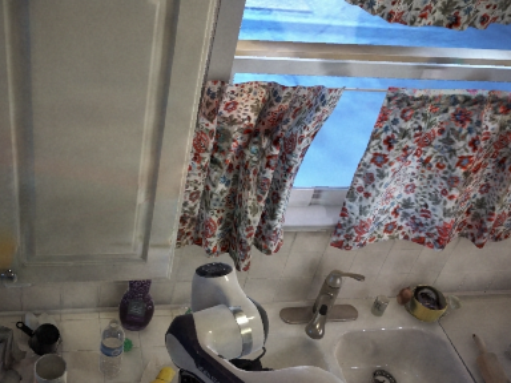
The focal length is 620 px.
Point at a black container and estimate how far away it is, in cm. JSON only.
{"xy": [41, 345], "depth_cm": 168.6}
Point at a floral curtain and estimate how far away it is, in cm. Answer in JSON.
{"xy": [451, 190], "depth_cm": 165.7}
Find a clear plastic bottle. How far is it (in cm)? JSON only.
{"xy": [115, 346], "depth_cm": 161.2}
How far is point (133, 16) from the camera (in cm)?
94.9
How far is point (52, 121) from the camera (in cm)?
104.9
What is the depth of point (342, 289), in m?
2.003
